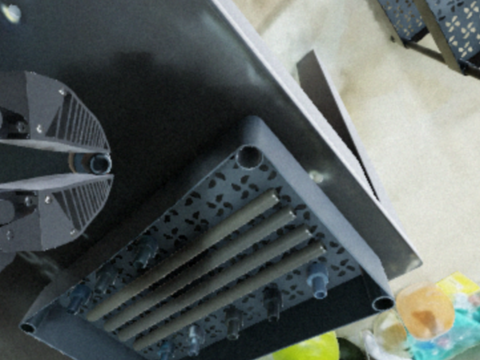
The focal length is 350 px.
Q: how much do we translate the arm in the plane perpendicular to the gripper's axis to target the metallic grey pole at x=214, y=233
Use centimeters. Format: JSON Count right and up as positive.
A: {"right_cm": 4.9, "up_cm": -6.0}
Q: 30 cm forward along the gripper axis — would that still leave it short of the metallic grey pole at x=214, y=233? Format: JSON
A: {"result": false}
